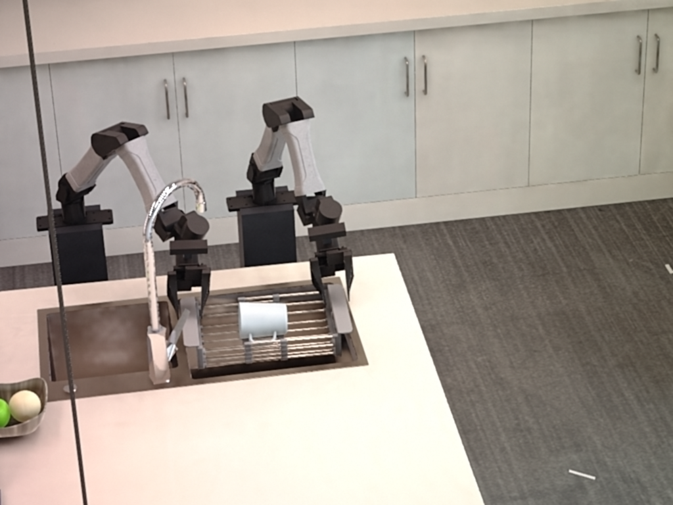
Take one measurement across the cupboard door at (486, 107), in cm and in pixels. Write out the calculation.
Actual size ≈ 40.0 cm
Edges: (414, 109), (529, 107)
Apparent size = sqrt((529 - 414)^2 + (109 - 107)^2) = 115 px
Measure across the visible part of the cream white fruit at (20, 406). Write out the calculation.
Actual size ≈ 6.8 cm
Edges: (10, 412), (38, 398)
Apparent size = sqrt((38 - 10)^2 + (412 - 398)^2) = 31 px
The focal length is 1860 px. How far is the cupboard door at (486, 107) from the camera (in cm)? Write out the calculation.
Distance from the camera = focal length * actual size / apparent size = 1860 * 40.0 / 115 = 647.0 cm
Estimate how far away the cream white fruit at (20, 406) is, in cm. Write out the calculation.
Distance from the camera = focal length * actual size / apparent size = 1860 * 6.8 / 31 = 408.0 cm
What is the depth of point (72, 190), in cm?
475.6
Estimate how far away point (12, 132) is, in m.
6.11
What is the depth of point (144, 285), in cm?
463.3
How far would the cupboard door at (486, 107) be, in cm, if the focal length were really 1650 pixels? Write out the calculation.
Distance from the camera = focal length * actual size / apparent size = 1650 * 40.0 / 115 = 573.9 cm
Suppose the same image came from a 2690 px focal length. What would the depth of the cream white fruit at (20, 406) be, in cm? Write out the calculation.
Distance from the camera = focal length * actual size / apparent size = 2690 * 6.8 / 31 = 590.1 cm
